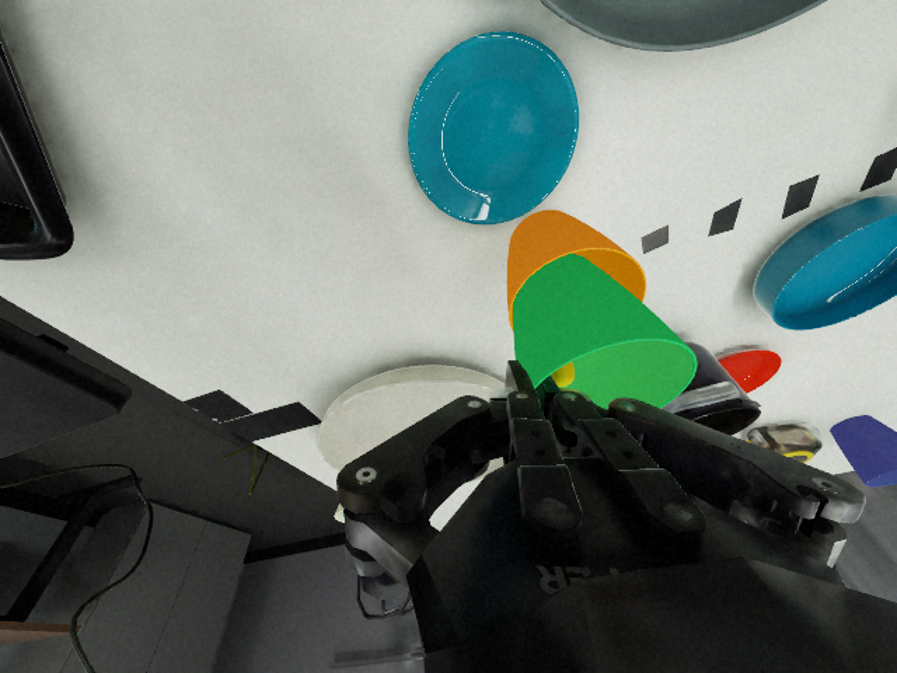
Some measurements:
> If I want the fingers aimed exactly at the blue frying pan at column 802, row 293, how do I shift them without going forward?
You point straight at the blue frying pan at column 802, row 293 after moving 273 millimetres to the right and 16 millimetres up.
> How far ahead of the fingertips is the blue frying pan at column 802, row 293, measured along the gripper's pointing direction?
The fingertips would draw level with the blue frying pan at column 802, row 293 after a forward move of 153 millimetres.
